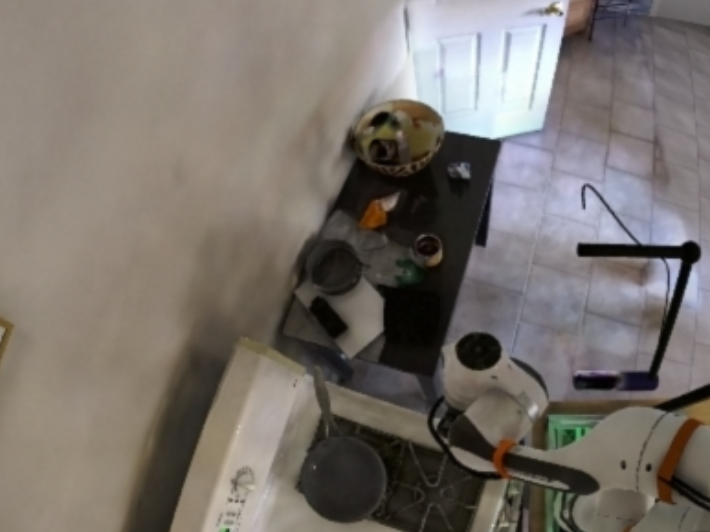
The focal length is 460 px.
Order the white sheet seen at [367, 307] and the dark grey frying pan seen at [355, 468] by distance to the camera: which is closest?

The dark grey frying pan

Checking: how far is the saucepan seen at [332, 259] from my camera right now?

Around 150.2 cm

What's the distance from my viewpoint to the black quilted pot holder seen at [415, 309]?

Around 137.5 cm

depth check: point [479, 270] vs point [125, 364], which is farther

Point [479, 270]

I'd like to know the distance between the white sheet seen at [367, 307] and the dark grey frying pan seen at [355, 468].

Around 52.4 cm

